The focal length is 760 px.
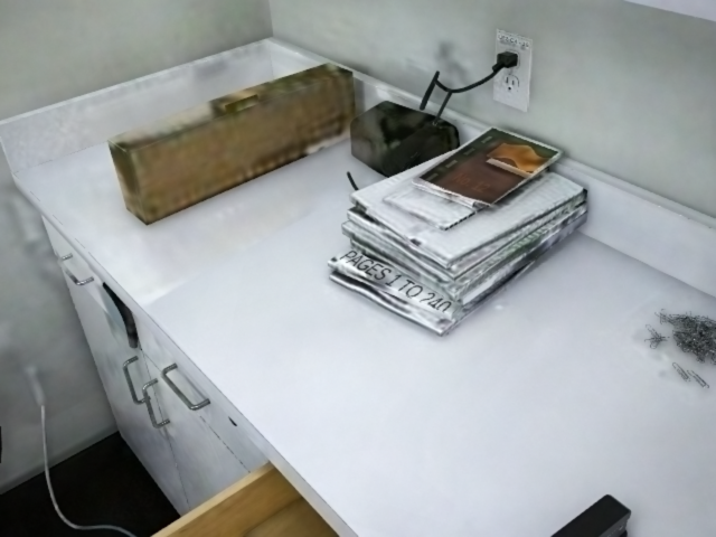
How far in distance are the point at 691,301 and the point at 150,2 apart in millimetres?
1125

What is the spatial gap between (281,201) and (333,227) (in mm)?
129

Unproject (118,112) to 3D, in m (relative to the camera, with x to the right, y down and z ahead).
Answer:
(-0.481, -0.313, 1.515)

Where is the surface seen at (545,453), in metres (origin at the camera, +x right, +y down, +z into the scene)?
(0.204, 0.202, 0.824)

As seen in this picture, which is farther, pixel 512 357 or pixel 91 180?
pixel 91 180

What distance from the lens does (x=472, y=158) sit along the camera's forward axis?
3.744ft

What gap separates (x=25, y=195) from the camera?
1.43 m

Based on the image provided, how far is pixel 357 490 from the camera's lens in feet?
2.62

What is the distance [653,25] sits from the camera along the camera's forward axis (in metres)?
0.96

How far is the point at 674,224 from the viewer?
3.361 feet

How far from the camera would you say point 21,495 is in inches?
70.56

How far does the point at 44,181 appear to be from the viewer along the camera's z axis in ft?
4.60

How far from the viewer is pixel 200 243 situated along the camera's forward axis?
120.3cm

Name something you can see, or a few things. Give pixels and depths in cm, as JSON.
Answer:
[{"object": "brown box", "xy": [216, 142], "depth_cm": 127.6}]

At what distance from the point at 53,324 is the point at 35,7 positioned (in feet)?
2.19

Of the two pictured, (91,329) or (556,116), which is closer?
(556,116)

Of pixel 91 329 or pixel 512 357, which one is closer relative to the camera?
pixel 512 357

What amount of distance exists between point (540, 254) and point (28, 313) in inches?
42.95
